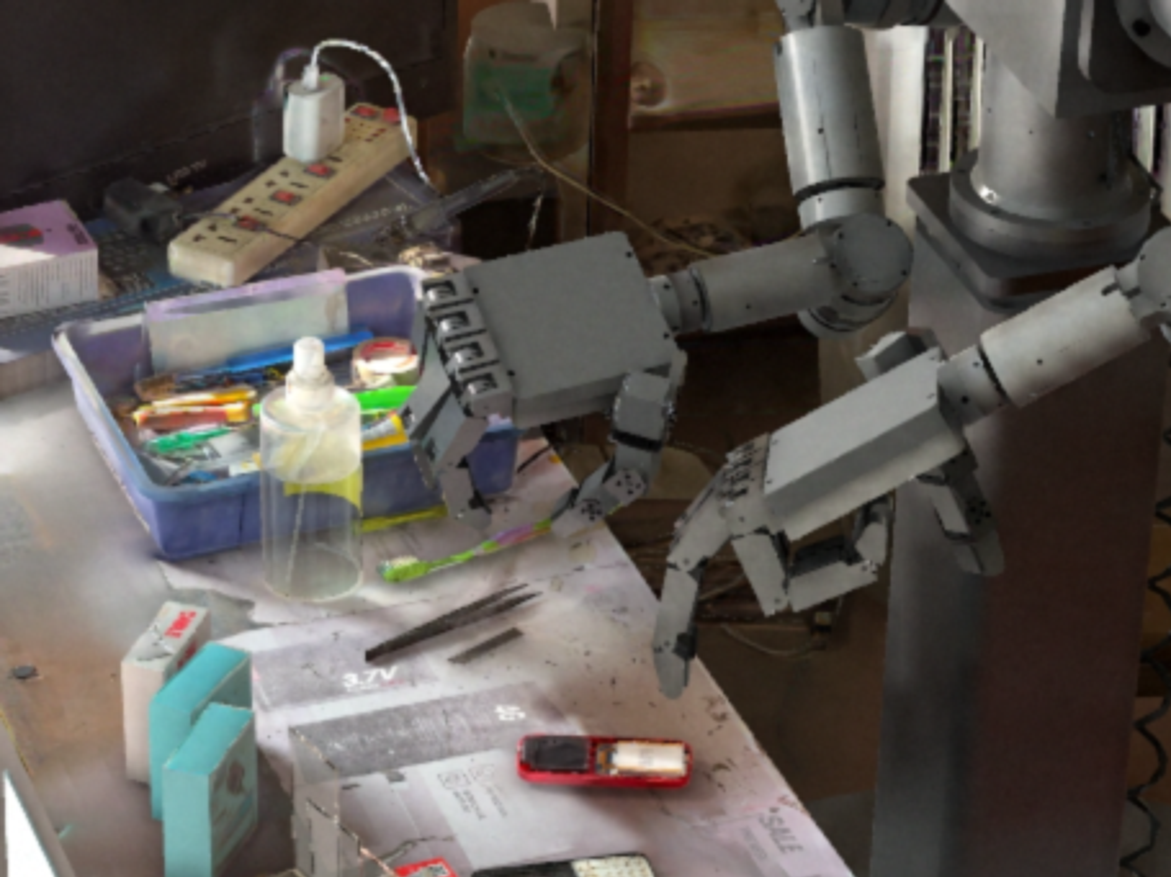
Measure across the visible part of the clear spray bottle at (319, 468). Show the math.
Real size: about 6.9 cm
Endpoints: (260, 468), (362, 468)
Size in pixels = 362 - 260 = 102 px
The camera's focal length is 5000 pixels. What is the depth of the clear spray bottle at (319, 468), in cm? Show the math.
Distance from the camera = focal length * real size / size in pixels = 5000 * 6.9 / 102 = 338.2 cm
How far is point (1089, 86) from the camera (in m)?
3.118
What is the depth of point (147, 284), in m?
3.722
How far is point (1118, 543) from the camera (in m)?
3.433
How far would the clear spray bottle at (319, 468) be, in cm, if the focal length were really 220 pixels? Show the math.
Distance from the camera = focal length * real size / size in pixels = 220 * 6.9 / 102 = 14.9 cm
